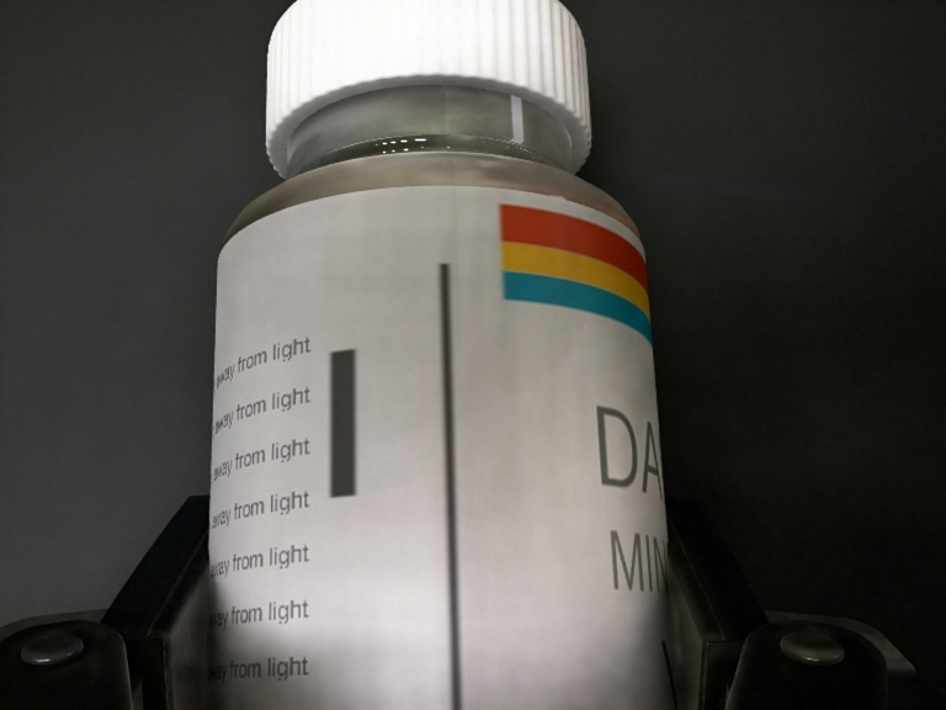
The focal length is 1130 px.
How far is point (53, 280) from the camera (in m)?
0.170
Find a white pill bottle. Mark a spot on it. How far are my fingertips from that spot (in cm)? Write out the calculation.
Where the fingertips would meet: at (446, 560), depth ≈ 14.2 cm
White pill bottle: at (501, 540), depth ≈ 10.2 cm
Ahead = object depth - fingertip depth = 10.2 - 14.2 = -4.0 cm
Right of the fingertips ≈ 0.6 cm
Down from the fingertips ≈ -0.9 cm
Distance = √(ahead² + right² + down²) = √((-4.0)² + 0.6² + (-0.9)²) = 4.1 cm
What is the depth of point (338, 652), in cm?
10.0
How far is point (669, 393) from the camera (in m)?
0.169
